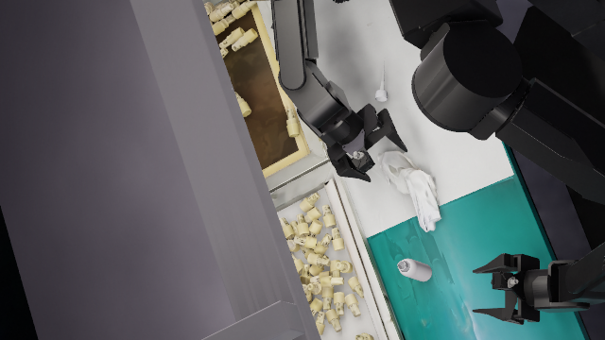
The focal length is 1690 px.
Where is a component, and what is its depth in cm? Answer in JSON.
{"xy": [355, 311], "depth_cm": 292.2}
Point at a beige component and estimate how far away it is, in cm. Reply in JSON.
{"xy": [292, 129], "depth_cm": 304.6}
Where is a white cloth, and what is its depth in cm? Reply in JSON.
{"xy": [398, 169], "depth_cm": 293.9}
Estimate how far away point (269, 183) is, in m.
3.052
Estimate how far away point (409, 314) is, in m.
2.895
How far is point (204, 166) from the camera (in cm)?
218.7
